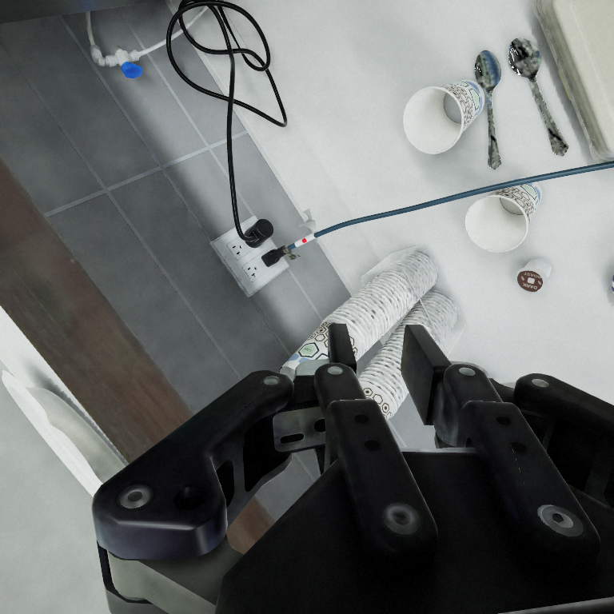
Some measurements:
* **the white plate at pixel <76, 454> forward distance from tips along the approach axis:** 0.08 m.
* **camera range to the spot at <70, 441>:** 0.28 m.
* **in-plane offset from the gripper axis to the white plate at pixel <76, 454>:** Left 0.17 m, down 0.11 m.
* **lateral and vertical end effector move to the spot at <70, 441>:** Left 0.18 m, down 0.10 m.
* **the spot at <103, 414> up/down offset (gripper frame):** Down 0.10 m.
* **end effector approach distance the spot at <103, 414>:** 0.10 m.
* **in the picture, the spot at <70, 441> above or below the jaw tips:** Below.
